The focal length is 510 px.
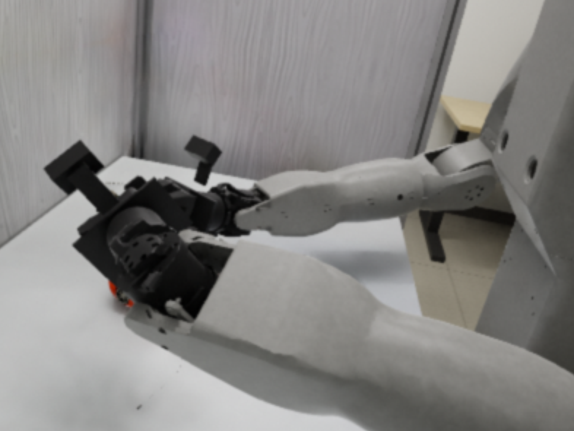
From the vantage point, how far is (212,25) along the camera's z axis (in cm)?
120.4

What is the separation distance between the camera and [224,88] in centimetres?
126.0

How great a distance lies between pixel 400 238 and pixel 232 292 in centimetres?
77.4

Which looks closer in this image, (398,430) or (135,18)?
(398,430)

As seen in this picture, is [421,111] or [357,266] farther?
[421,111]

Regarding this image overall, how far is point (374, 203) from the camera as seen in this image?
33.53 inches

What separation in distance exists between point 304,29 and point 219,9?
203 millimetres

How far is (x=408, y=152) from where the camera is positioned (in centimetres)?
125.1

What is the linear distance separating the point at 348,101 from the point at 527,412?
98.5 cm

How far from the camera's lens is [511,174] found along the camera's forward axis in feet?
2.04

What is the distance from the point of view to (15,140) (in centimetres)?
83.2

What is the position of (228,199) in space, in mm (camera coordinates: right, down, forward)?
(-87, -24, 765)

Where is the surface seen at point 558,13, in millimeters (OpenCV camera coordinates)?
(302, -224, 576)

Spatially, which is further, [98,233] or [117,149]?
[117,149]

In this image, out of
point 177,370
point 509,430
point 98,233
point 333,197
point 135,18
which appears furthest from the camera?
point 135,18

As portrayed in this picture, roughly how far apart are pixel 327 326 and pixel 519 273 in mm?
436

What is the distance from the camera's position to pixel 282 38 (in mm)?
1197

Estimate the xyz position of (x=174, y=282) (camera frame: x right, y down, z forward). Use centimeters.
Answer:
(-8.5, 5.1, 38.9)

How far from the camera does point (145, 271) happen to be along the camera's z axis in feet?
1.26

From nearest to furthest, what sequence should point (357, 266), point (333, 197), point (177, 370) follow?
point (177, 370) < point (333, 197) < point (357, 266)

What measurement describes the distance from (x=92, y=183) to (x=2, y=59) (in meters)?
0.43

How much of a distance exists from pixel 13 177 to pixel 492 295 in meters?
0.78

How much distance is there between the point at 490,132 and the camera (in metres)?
0.92
